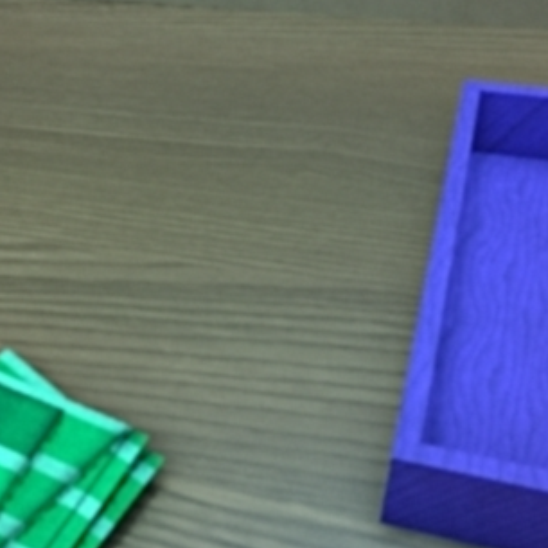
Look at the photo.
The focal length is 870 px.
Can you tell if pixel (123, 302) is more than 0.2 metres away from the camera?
yep
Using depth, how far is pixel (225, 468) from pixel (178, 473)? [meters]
0.018 metres
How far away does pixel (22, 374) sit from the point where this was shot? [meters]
0.331 metres
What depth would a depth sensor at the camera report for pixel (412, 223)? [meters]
0.428 metres
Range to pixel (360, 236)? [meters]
0.421 metres
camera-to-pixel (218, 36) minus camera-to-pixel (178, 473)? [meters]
0.250 metres
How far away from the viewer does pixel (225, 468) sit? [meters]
0.321 metres
